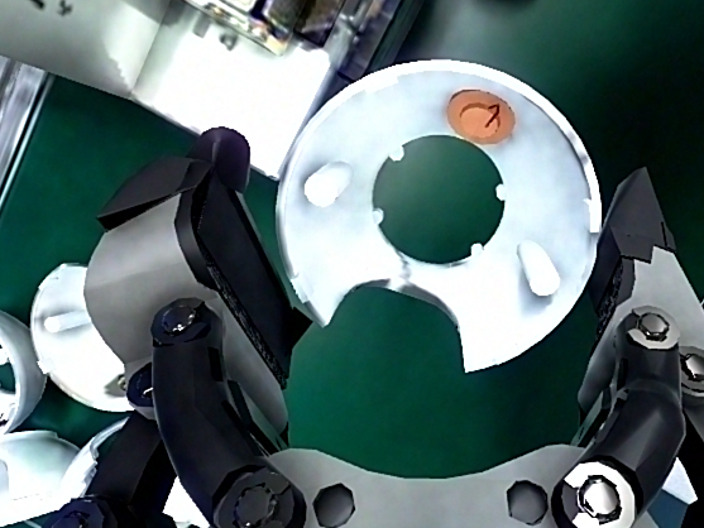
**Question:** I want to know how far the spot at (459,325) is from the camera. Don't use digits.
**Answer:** one hundred thirty-seven millimetres

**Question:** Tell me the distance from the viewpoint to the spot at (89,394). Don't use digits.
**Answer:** two hundred sixty-three millimetres

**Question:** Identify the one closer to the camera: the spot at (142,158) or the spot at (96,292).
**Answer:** the spot at (96,292)

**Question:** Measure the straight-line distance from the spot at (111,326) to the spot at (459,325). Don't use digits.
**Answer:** eighty-six millimetres

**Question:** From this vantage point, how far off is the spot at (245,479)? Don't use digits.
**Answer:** sixty-three millimetres

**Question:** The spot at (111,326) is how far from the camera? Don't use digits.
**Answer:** eighty-nine millimetres

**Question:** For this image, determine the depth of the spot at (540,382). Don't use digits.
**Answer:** two hundred thirty-seven millimetres

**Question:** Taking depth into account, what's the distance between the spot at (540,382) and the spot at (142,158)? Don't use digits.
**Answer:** two hundred forty millimetres

